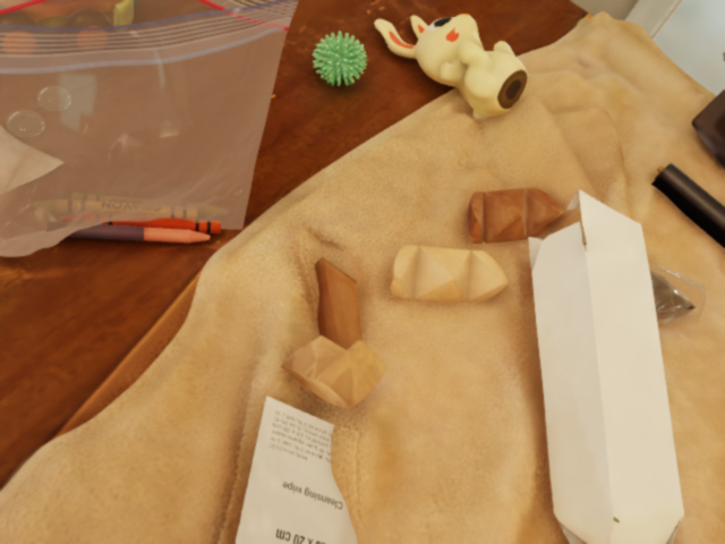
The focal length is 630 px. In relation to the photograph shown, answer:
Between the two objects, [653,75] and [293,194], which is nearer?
[293,194]

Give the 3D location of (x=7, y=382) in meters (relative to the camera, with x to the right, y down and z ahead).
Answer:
(-0.165, 0.051, 0.291)

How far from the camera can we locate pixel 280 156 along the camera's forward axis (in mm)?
420

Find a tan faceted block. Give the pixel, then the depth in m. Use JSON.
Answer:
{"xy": [341, 380], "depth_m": 0.277}

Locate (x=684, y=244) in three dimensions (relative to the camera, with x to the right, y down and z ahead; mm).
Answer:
(246, -21, 478)

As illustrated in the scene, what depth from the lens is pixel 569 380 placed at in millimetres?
315

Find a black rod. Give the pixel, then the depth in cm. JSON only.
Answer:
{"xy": [690, 197], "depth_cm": 49.1}

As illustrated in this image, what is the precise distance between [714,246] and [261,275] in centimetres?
36.0

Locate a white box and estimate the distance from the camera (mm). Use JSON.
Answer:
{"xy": [621, 448], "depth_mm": 288}

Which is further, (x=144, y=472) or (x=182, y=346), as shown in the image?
(x=182, y=346)

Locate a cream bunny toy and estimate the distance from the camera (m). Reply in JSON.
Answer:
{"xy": [468, 64], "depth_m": 0.471}

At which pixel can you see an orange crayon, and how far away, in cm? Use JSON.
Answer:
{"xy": [192, 224], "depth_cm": 36.0}

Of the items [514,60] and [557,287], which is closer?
[557,287]

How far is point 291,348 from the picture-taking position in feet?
1.040

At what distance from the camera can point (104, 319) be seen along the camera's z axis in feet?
1.057

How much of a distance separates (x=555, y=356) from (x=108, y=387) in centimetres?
22.6

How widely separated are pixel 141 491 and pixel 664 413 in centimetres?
25.2

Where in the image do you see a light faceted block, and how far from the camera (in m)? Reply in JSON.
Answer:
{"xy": [417, 266], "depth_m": 0.371}

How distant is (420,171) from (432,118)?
0.061m

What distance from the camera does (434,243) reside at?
40.3 cm

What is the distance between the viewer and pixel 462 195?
43.4cm

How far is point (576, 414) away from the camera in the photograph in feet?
1.000

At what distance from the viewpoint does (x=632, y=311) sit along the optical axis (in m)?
0.332
